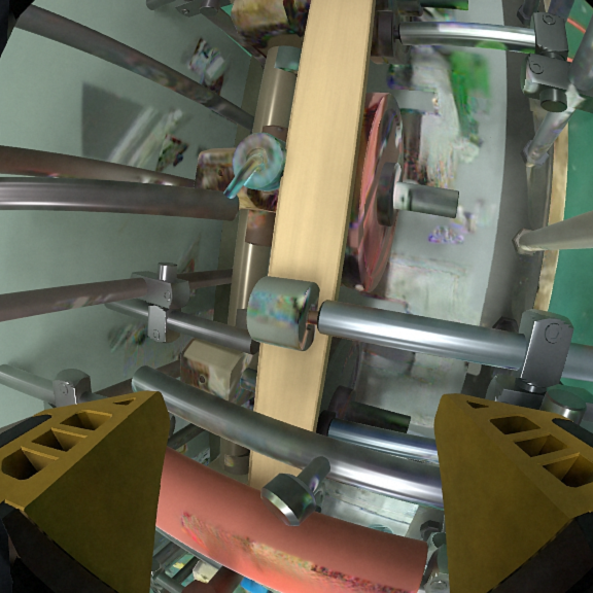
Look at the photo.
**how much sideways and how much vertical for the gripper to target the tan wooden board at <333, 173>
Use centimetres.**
right 1.9 / up 4.5

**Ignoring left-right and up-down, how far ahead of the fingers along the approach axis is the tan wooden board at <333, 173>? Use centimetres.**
18.5

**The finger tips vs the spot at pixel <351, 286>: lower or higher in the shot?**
lower

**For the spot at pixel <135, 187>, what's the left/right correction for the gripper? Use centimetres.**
left 12.7

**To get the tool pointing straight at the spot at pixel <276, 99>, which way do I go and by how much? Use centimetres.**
left 4.5 / up 12.9

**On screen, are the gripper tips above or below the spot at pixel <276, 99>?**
below

